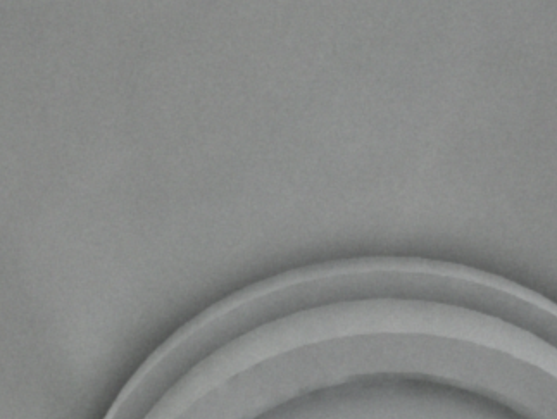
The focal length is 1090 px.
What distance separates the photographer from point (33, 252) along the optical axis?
0.488 ft

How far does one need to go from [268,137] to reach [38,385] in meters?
0.05

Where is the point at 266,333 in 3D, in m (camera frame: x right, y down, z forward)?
(-0.002, 0.016, 0.139)

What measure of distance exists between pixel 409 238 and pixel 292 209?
0.02 metres

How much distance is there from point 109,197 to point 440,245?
0.04 metres

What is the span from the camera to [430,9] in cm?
14.2

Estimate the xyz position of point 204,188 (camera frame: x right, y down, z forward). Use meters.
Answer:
(-0.010, -0.003, 0.147)

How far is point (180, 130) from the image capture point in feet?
0.48

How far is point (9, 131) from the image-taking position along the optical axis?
14.6 centimetres

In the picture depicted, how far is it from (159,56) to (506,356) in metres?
0.06

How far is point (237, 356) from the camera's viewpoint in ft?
0.45

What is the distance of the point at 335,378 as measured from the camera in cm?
13.2

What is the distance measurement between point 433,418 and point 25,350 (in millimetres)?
57

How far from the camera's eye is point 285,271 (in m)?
0.15

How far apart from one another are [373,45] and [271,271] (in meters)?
0.03

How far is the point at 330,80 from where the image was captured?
0.14 m

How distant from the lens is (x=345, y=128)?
0.14 m

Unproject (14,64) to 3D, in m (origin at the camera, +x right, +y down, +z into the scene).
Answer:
(-0.034, -0.019, 0.145)
